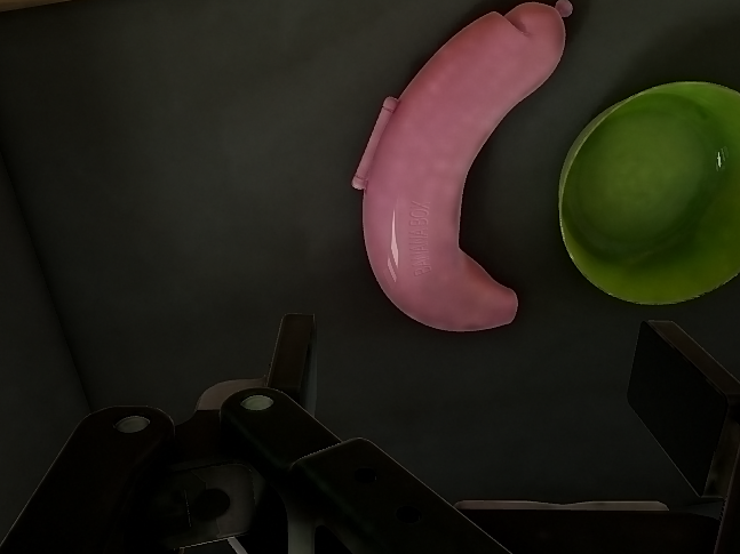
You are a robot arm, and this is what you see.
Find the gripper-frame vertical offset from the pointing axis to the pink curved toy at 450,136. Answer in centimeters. The up/down offset of the pink curved toy at 450,136 from the tool axis, in the end effector's frame, is 1.5 cm up.
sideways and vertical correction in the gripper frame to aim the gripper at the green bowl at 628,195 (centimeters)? Shift 13.8 cm to the right and 2.8 cm down.
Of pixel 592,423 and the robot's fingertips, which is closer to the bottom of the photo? Pixel 592,423 is closer to the bottom edge than the robot's fingertips.
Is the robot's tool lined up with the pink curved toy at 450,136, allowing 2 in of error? yes
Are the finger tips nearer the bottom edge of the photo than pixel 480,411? No.
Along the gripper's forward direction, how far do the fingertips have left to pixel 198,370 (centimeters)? Pixel 198,370: 26.2 cm.
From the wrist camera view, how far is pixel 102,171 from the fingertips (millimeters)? About 315 mm straight-line.
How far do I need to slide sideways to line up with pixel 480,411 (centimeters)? My estimate is 5.8 cm to the right.
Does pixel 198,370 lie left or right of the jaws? Left!
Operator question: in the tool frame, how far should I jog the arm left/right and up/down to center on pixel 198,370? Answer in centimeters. The alignment correction needed for pixel 198,370 in the gripper's own frame is 12.8 cm to the left and 14.3 cm down.
